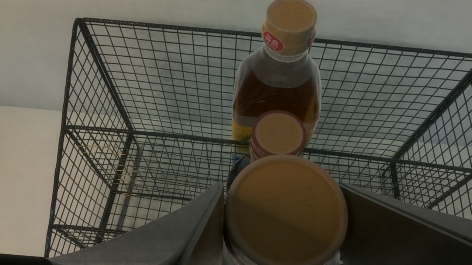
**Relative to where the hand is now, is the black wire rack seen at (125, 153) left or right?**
left

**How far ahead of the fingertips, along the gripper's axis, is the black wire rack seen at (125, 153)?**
approximately 25.3 centimetres

